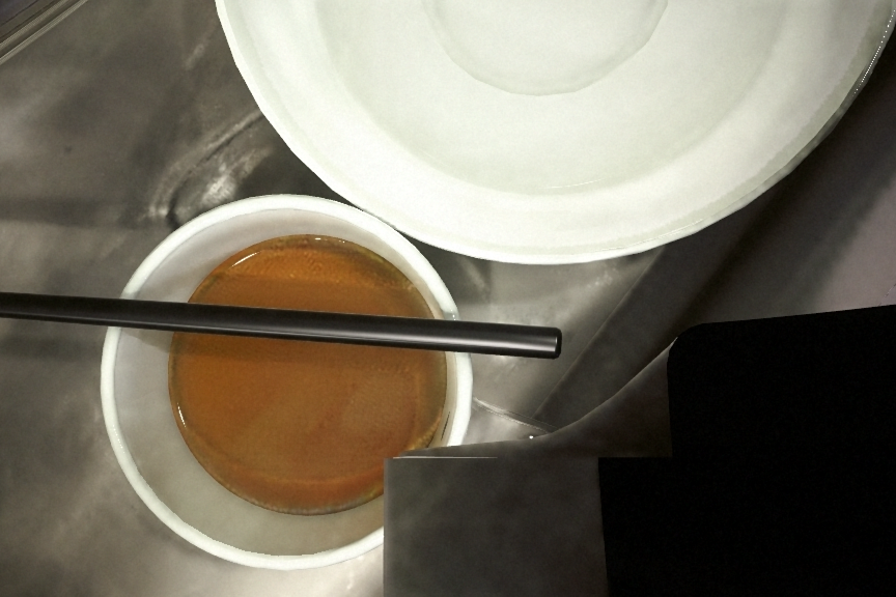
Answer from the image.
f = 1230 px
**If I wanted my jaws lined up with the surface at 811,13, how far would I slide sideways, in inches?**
right by 5.0 inches

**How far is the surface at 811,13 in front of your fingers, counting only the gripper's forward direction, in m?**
0.233 metres

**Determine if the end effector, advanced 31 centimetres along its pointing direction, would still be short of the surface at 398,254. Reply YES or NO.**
NO

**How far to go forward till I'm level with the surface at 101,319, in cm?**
16.9 centimetres

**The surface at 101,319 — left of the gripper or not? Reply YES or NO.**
YES

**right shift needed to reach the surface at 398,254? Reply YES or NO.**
YES

